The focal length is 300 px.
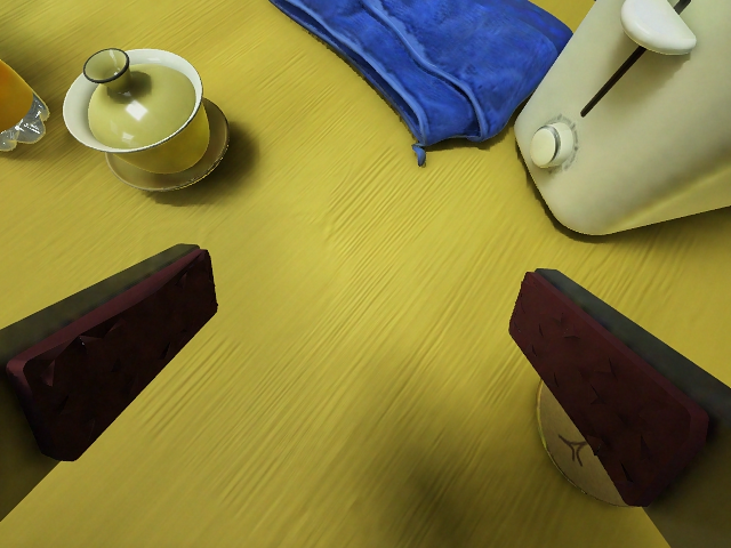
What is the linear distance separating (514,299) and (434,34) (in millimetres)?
241

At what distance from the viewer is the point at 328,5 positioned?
0.919ft

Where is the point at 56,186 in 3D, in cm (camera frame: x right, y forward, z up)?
(-25.6, 24.9, 7.2)

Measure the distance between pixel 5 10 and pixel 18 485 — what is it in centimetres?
52.1

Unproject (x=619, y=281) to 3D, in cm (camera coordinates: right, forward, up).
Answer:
(19.8, 23.4, -0.6)

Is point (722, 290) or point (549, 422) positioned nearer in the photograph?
point (549, 422)

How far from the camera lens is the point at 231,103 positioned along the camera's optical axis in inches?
10.97

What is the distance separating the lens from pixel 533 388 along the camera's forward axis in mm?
208

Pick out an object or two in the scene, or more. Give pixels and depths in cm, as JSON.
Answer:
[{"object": "teacup lid", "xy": [147, 89], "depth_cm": 19.3}]

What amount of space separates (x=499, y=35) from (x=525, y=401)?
0.972 ft

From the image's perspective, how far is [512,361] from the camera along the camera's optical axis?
0.214 metres

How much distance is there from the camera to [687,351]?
218 millimetres

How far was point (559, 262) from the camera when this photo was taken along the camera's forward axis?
0.237 m

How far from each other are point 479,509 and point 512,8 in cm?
40.8

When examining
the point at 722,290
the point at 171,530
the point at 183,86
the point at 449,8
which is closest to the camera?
the point at 171,530

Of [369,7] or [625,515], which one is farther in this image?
[369,7]

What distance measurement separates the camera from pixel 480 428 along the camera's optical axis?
200 mm

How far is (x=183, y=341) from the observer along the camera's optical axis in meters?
0.062
